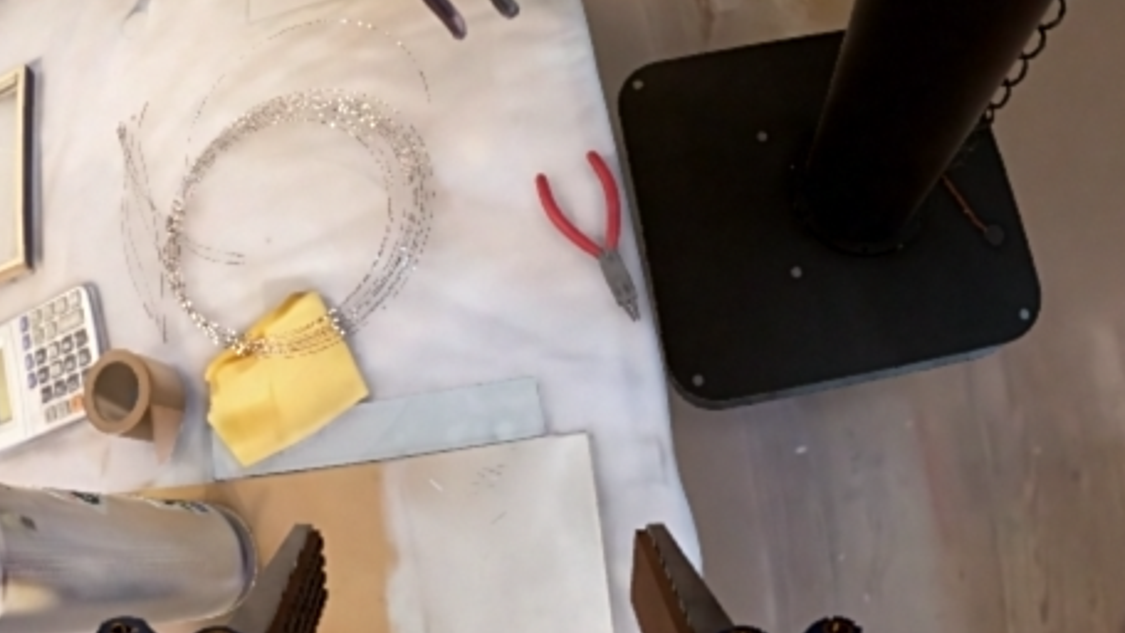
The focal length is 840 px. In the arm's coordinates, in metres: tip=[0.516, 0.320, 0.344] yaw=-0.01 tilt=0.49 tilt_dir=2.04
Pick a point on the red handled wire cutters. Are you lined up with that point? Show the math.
Red handled wire cutters: pixel (619, 273)
Spot straight below the gripper: (596, 526)
Offset right in the image ≈ 0.019 m
Offset up in the image ≈ 0.161 m
Image right, in the arm's axes = (cos(yaw), sin(yaw)) = (cos(-0.01), sin(-0.01)) = (1.000, -0.010)
Image up, in the arm's axes = (-sin(yaw), cos(yaw)) = (0.010, 1.000)
Move = offset right × image right + offset up × image up = 0.019 × (1.000, -0.010) + 0.161 × (0.010, 1.000) = (0.021, 0.161) m
New position = tip + move = (0.516, 0.320) + (0.021, 0.161) = (0.537, 0.481) m
Distance to move = √(0.021² + 0.161²) = 0.162 m
Lined up (within 0.02 m)? 0.162 ≥ 0.02, so no
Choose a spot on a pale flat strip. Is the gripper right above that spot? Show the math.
Pale flat strip: pixel (421, 431)
Spot straight below the gripper: (596, 526)
Offset right in the image ≈ -0.115 m
Offset up in the image ≈ 0.063 m
Image right, in the arm's axes = (cos(yaw), sin(yaw)) = (cos(-0.01), sin(-0.01)) = (1.000, -0.010)
Image up, in the arm's axes = (-sin(yaw), cos(yaw)) = (0.010, 1.000)
Move = offset right × image right + offset up × image up = -0.115 × (1.000, -0.010) + 0.063 × (0.010, 1.000) = (-0.114, 0.064) m
New position = tip + move = (0.516, 0.320) + (-0.114, 0.064) = (0.402, 0.384) m
Distance to move = √((-0.114)² + 0.064²) = 0.131 m
Lined up (within 0.02 m)? 0.131 ≥ 0.02, so no
